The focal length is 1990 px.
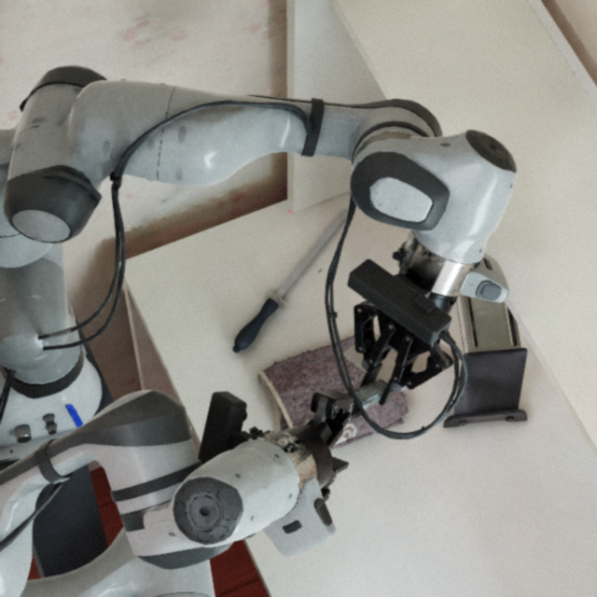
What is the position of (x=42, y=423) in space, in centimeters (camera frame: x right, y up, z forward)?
(-36.3, -17.8, 281.2)

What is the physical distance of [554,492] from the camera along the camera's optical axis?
9.258 ft

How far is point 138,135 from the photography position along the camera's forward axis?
2188 mm

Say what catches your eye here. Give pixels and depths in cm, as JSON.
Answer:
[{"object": "sharpening steel", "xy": [247, 332], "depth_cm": 292.3}]

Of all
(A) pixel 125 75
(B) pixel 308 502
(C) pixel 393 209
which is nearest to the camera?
(B) pixel 308 502

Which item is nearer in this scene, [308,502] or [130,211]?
[308,502]

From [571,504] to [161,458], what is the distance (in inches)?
37.96

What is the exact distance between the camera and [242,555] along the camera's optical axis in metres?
3.59

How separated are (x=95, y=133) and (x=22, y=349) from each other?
0.42 m

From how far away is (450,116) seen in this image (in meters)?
2.51

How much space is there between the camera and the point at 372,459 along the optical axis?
9.351 feet

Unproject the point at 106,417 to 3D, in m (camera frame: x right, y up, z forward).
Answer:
(-0.196, -0.121, 2.028)

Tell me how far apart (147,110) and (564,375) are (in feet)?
1.90

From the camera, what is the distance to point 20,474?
2067 mm

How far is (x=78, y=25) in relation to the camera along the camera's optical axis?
2.59 metres

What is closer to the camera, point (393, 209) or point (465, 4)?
point (393, 209)

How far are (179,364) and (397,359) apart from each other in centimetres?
67.0

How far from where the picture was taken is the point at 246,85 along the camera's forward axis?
2872mm
